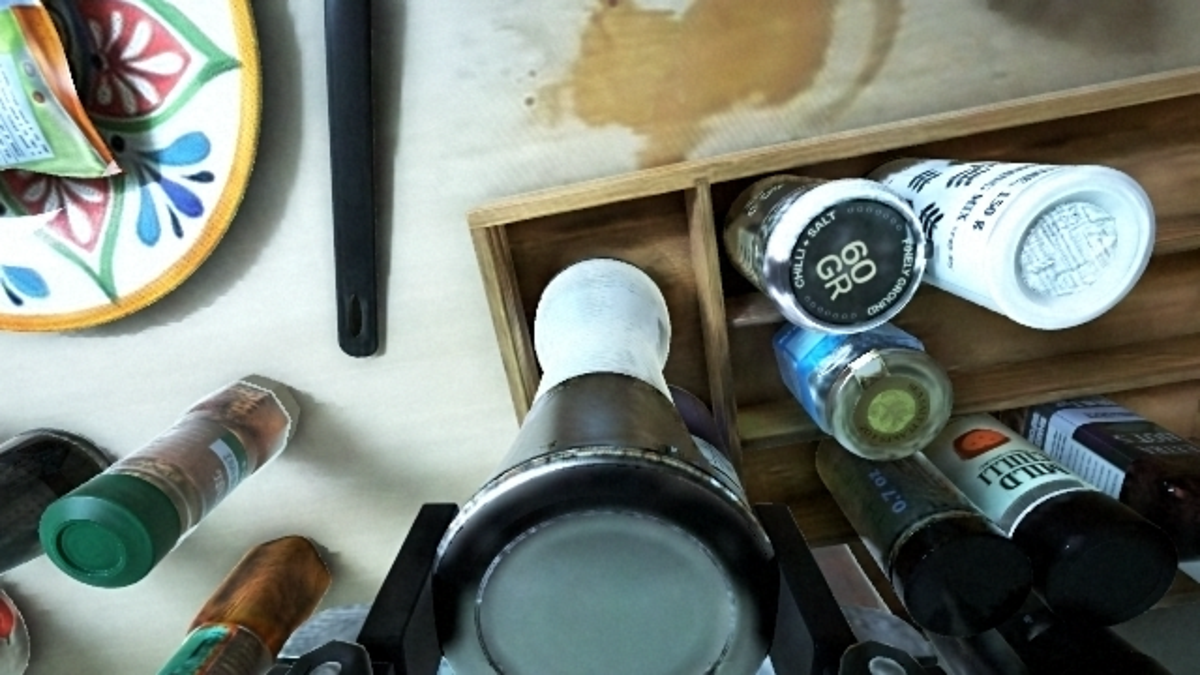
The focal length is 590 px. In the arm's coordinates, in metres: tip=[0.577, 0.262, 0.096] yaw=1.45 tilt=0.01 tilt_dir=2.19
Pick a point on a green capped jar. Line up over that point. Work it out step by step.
Green capped jar: at (255, 411)
Spot straight below the gripper: (602, 452)
Gap right in the picture ≈ -0.169 m
Gap up in the picture ≈ -0.043 m, after correcting for the viewing angle (in raw pixels, the point is above the landing spot)
Picture right, in the arm's axes = (cos(yaw), sin(yaw)) = (cos(1.45), sin(1.45)) = (0.121, 0.993)
Picture up, in the arm's axes = (-sin(yaw), cos(yaw)) = (-0.993, 0.121)
Move = gap right × picture right + gap up × picture up = -0.169 × (0.121, 0.993) + (-0.043) × (-0.993, 0.121) = (0.022, -0.173) m
New position = tip + move = (0.577, 0.262) + (0.022, -0.173) = (0.599, 0.089) m
Length of the move = √(0.022² + (-0.173)²) = 0.174 m
Lined up already (within 0.02 m)? 0.174 ≥ 0.02, so no
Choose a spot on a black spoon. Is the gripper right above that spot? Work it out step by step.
Black spoon: at (351, 269)
Spot straight below the gripper: (602, 452)
Gap right in the picture ≈ -0.124 m
Gap up in the picture ≈ 0.022 m
Picture right, in the arm's axes = (cos(yaw), sin(yaw)) = (cos(1.45), sin(1.45)) = (0.121, 0.993)
Picture up, in the arm's axes = (-sin(yaw), cos(yaw)) = (-0.993, 0.121)
Move = gap right × picture right + gap up × picture up = -0.124 × (0.121, 0.993) + 0.022 × (-0.993, 0.121) = (-0.037, -0.120) m
New position = tip + move = (0.577, 0.262) + (-0.037, -0.120) = (0.540, 0.142) m
Length of the move = √((-0.037)² + (-0.120)²) = 0.126 m
Lined up (within 0.02 m)? 0.126 ≥ 0.02, so no
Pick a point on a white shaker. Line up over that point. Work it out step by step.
White shaker: at (1050, 254)
Spot straight below the gripper: (602, 452)
Gap right in the picture ≈ 0.138 m
Gap up in the picture ≈ 0.049 m
Picture right, in the arm's axes = (cos(yaw), sin(yaw)) = (cos(1.45), sin(1.45)) = (0.121, 0.993)
Picture up, in the arm's axes = (-sin(yaw), cos(yaw)) = (-0.993, 0.121)
Move = gap right × picture right + gap up × picture up = 0.138 × (0.121, 0.993) + 0.049 × (-0.993, 0.121) = (-0.032, 0.143) m
New position = tip + move = (0.577, 0.262) + (-0.032, 0.143) = (0.545, 0.405) m
Length of the move = √((-0.032)² + 0.143²) = 0.147 m
Lined up already (within 0.02 m)? 0.147 ≥ 0.02, so no
